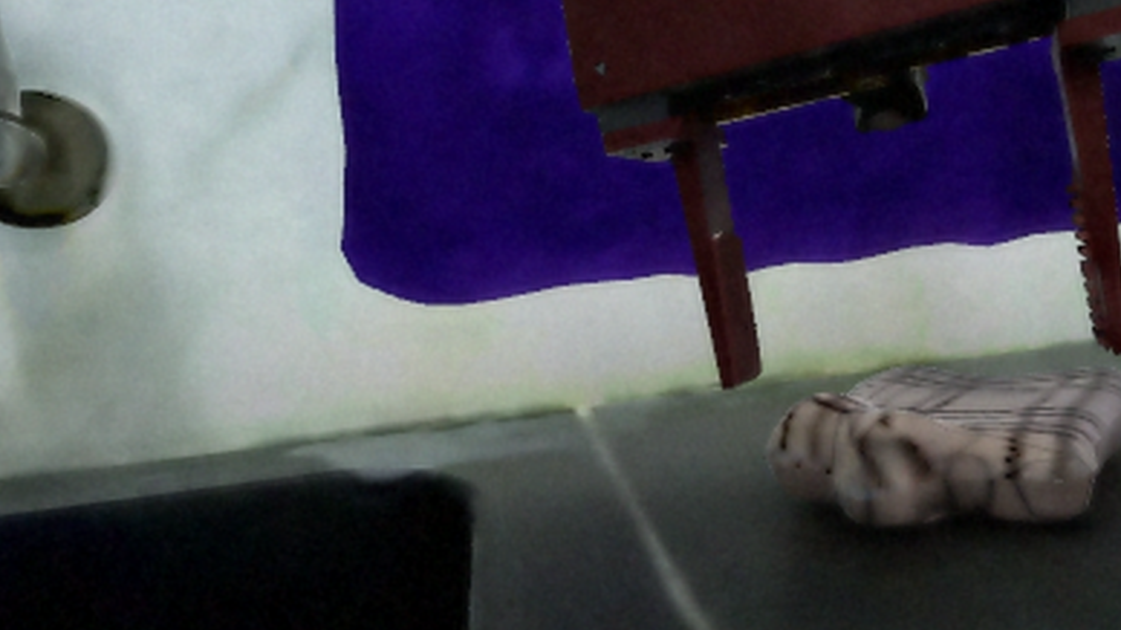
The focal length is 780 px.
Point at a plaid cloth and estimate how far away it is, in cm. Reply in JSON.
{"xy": [1024, 463], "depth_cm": 23.3}
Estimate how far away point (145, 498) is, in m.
0.340
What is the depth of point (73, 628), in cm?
33.0
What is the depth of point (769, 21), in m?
0.210
